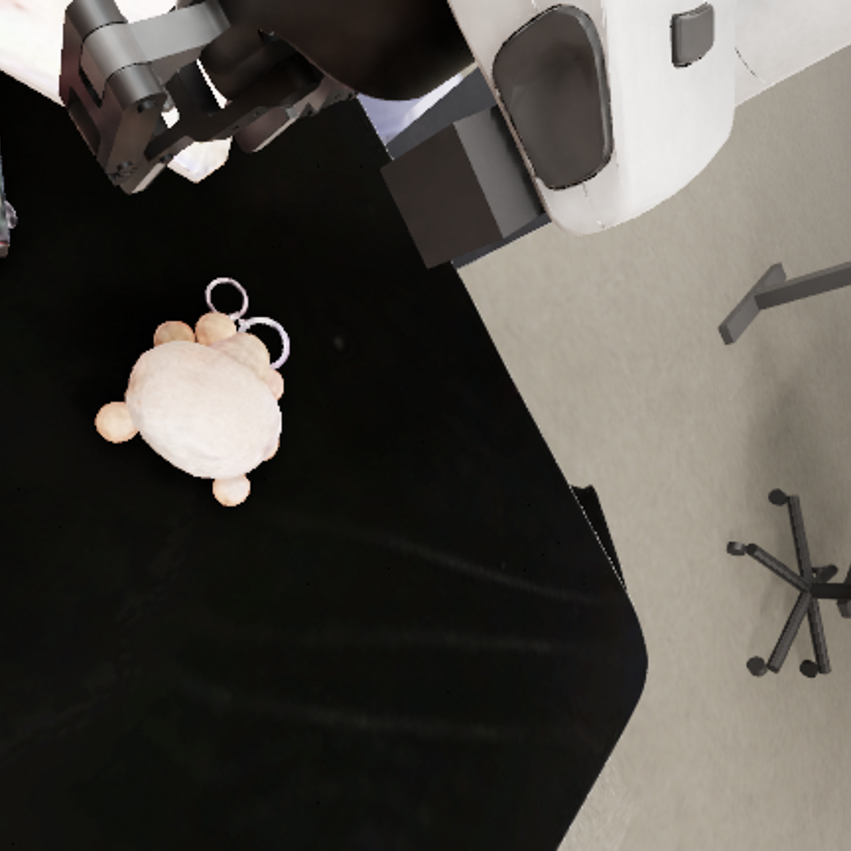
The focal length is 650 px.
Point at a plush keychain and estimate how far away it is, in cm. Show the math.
Pixel: (199, 391)
Endpoints: (152, 348), (281, 430)
Apparent span = √((281 − 152)² + (430 − 348)²) = 153 px
Physical span ≈ 6.5 cm
Depth = focal length × physical span ÷ apparent span = 650 × 6.5 ÷ 153 = 27.6 cm
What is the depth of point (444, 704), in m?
0.387
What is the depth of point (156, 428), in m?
0.273
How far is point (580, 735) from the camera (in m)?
0.455
